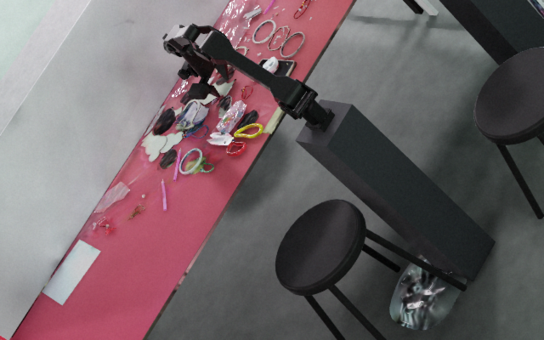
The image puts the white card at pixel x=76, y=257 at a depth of 446 centimetres.
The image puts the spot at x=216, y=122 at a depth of 438 centimetres.
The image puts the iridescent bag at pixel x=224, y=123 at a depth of 432 centimetres.
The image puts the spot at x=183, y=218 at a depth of 420 centimetres.
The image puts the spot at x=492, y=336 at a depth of 418 centimetres.
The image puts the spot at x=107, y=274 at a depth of 429 centimetres.
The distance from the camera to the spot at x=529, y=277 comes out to 422 centimetres.
